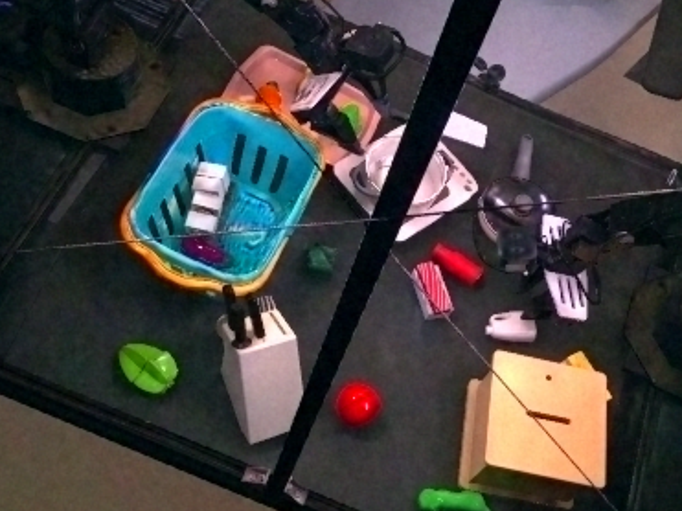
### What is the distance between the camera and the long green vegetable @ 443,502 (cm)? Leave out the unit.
113.7

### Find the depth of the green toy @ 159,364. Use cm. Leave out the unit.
115.7

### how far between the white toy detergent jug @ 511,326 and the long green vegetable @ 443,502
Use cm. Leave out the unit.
27.0

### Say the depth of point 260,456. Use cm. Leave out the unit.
115.7

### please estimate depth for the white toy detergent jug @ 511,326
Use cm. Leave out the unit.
127.6

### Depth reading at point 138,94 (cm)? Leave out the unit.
134.6

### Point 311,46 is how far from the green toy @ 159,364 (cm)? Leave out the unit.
43.0

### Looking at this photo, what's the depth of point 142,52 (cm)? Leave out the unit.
138.4

